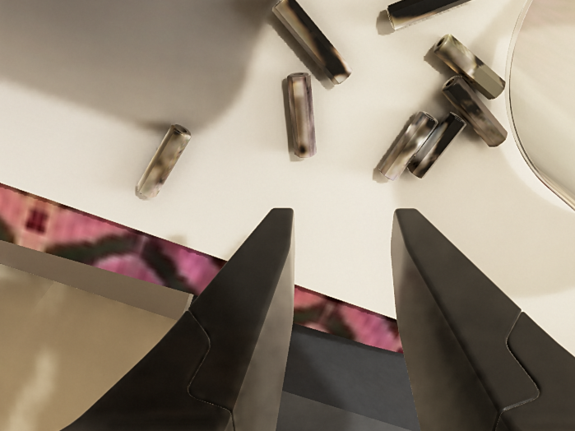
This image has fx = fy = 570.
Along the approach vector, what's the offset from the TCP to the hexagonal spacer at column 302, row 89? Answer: The hexagonal spacer at column 302, row 89: 5.6 cm.
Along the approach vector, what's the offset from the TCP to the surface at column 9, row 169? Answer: The surface at column 9, row 169: 5.8 cm.
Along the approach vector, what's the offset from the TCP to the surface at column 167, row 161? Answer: The surface at column 167, row 161: 5.2 cm.
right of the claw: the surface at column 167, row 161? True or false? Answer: False.
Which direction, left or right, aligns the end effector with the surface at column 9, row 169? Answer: left
